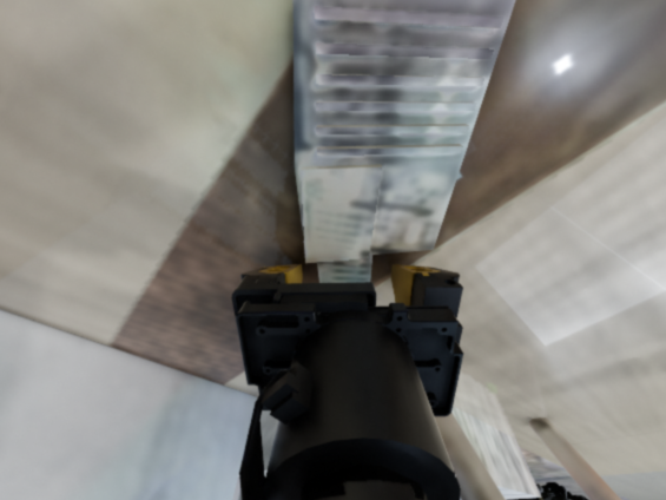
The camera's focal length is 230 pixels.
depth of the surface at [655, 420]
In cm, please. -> Depth: 45.7 centimetres.
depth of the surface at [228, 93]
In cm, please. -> Depth: 12.0 centimetres.
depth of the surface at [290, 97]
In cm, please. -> Depth: 12.0 centimetres.
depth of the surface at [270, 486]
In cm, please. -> Depth: 7.0 centimetres.
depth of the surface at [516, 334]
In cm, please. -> Depth: 26.6 centimetres.
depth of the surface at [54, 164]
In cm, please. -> Depth: 15.0 centimetres.
